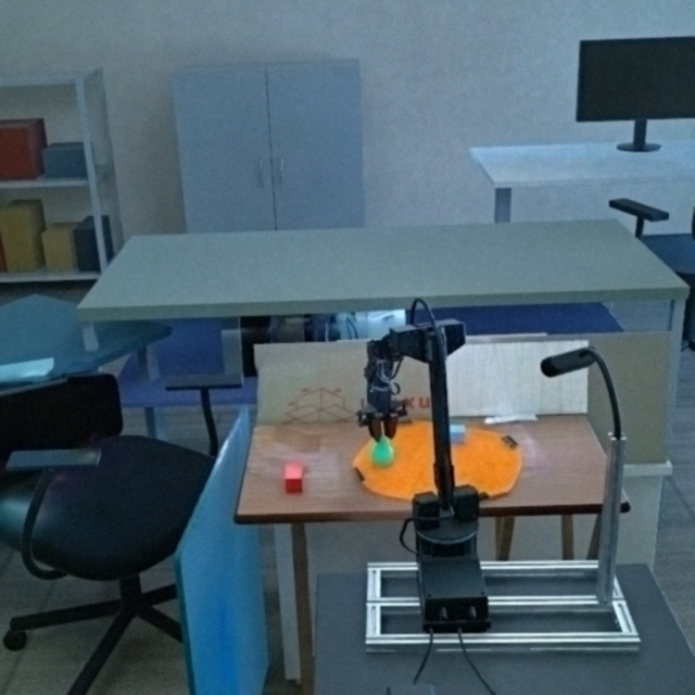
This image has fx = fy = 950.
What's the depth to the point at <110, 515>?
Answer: 2.10 metres
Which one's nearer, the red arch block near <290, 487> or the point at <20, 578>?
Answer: the red arch block near <290, 487>
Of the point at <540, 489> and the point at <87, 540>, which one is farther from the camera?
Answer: the point at <87, 540>
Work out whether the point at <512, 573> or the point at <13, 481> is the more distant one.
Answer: the point at <13, 481>
